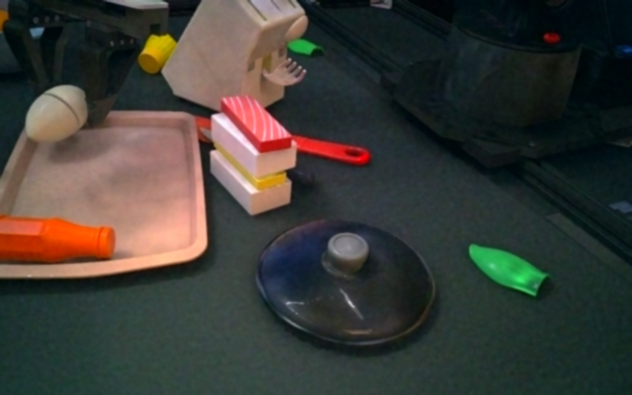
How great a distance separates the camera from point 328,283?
343mm

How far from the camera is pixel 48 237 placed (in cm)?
34.3

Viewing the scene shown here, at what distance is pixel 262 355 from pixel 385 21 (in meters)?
0.686

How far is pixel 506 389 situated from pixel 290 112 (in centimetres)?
35.8

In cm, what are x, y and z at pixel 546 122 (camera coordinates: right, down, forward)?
(22.3, -7.2, 52.9)

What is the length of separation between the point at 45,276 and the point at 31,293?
15 millimetres

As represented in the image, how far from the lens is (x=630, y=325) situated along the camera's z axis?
36.2cm

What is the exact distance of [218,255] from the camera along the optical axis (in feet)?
1.258

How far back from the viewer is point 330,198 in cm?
45.2

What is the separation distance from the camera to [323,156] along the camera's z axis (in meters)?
0.501

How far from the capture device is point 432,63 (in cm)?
63.0

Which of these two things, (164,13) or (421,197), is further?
(421,197)

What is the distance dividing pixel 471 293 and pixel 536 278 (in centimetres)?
4.7

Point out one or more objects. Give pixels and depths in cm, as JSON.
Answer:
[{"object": "striped toy food block", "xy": [251, 119], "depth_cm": 41.2}, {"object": "toy sauce bottle", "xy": [69, 242], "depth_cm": 34.7}, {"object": "toy food slice", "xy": [276, 178], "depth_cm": 41.4}, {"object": "black pot lid", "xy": [386, 293], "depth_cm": 34.2}, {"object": "green vegetable", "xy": [508, 269], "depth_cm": 38.3}]

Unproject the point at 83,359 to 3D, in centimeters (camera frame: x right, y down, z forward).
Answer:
(-12.9, 9.0, 30.3)

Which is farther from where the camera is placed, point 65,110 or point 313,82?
point 313,82

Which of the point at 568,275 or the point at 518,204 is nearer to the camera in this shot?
the point at 568,275

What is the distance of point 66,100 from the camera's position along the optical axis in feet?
1.474
